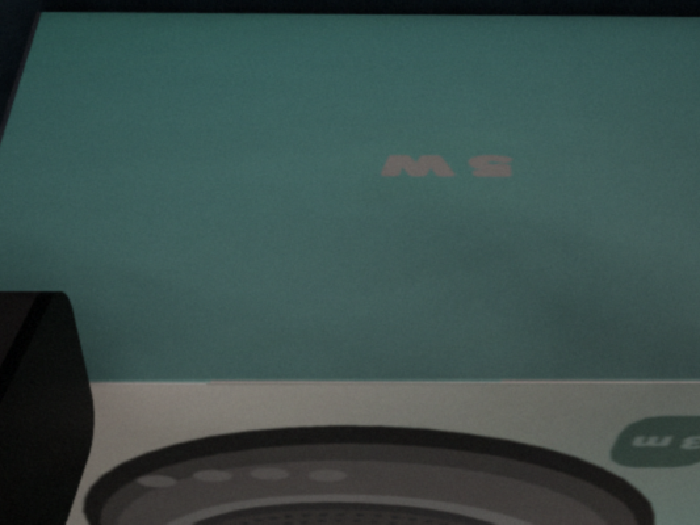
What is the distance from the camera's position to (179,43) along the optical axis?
0.581 ft

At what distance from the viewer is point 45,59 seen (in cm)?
17.3

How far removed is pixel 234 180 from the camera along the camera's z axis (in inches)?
5.94

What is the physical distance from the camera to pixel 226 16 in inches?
7.23

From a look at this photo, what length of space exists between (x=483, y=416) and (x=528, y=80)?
0.07 meters

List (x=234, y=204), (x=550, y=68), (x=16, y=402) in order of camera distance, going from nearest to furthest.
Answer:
(x=16, y=402) → (x=234, y=204) → (x=550, y=68)

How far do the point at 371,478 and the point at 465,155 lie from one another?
0.195 feet

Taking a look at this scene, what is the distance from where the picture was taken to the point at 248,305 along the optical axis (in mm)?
133

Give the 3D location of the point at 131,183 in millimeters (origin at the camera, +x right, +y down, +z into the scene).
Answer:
(-38, -14, 150)

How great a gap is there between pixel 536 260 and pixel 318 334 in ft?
0.12

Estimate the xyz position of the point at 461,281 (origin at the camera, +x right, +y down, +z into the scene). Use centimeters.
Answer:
(1.8, 0.3, 13.6)

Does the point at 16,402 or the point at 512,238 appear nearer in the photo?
the point at 16,402

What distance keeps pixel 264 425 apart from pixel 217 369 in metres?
0.01

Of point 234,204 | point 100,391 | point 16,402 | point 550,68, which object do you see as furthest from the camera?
point 550,68

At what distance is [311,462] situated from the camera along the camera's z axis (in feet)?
0.47

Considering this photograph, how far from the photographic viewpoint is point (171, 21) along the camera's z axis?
0.598ft

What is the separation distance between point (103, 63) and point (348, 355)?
0.09 m

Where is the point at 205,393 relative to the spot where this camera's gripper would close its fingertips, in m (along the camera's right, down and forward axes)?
(-0.034, 0.012, 0.026)

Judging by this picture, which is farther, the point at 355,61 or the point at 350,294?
the point at 355,61

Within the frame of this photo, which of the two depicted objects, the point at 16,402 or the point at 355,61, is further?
the point at 355,61

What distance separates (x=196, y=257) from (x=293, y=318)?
2.0cm

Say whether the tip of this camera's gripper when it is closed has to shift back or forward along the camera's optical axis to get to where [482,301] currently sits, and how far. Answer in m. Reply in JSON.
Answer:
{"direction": "forward", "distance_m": 0.034}

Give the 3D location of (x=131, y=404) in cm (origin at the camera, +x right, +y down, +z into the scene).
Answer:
(-3.2, 2.1, 12.8)

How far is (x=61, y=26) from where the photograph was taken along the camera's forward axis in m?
0.18

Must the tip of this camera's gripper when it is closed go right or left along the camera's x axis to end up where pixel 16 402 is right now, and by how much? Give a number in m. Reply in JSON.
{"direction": "left", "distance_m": 0.043}

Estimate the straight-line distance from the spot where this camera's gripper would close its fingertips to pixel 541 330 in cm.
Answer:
3.4

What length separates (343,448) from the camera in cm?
13.9
